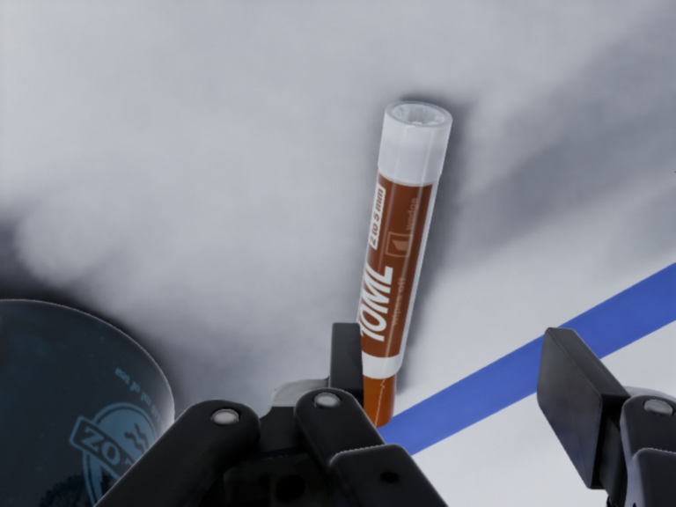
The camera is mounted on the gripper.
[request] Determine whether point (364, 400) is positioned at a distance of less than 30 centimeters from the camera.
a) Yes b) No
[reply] a) Yes
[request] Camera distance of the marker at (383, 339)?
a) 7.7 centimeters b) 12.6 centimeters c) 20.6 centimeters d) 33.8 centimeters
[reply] c) 20.6 centimeters
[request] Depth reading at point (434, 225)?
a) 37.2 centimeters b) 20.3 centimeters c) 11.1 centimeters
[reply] b) 20.3 centimeters
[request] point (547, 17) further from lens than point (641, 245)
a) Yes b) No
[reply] b) No
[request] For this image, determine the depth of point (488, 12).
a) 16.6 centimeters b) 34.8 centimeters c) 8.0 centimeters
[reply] a) 16.6 centimeters
